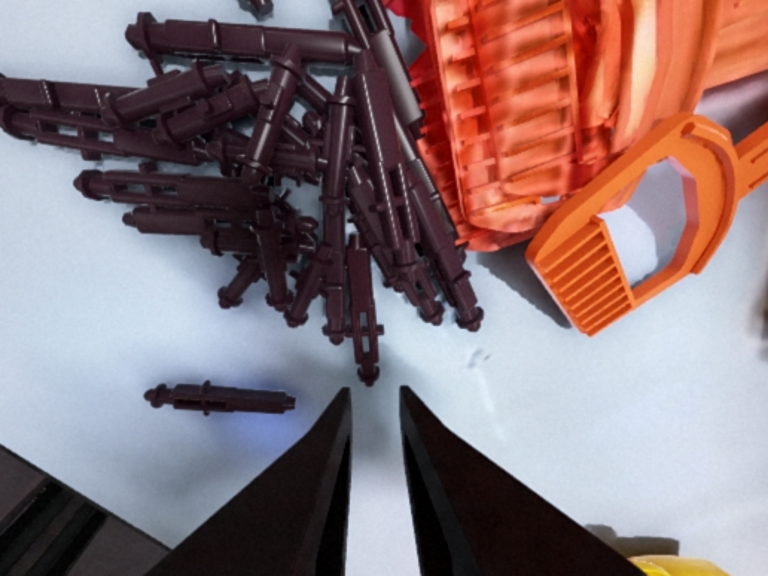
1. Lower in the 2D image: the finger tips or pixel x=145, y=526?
Pixel x=145, y=526.
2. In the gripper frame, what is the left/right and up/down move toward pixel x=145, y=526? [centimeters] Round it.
13cm to the left / 11cm down.
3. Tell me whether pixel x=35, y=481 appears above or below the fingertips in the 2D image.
Below.
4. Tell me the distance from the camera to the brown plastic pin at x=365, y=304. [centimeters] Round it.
12cm.
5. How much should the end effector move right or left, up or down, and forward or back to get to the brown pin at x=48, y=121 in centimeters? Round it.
10cm to the left / 9cm up / 2cm forward.
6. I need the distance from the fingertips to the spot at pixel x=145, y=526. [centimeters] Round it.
17cm.
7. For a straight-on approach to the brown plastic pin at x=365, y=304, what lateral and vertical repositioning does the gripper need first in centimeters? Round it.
0cm to the left / 3cm up.
